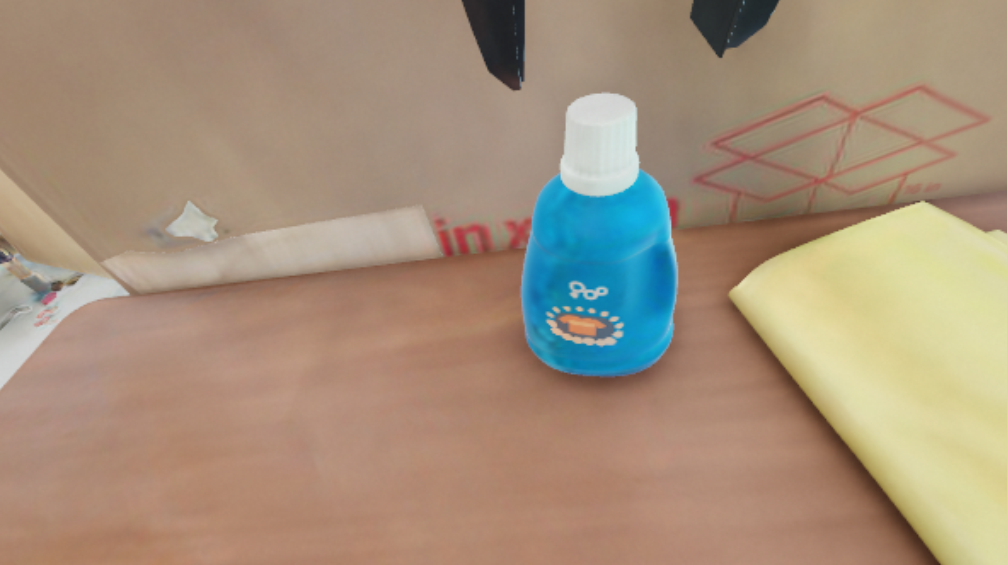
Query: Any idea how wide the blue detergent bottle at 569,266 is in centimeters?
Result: 6.0 cm
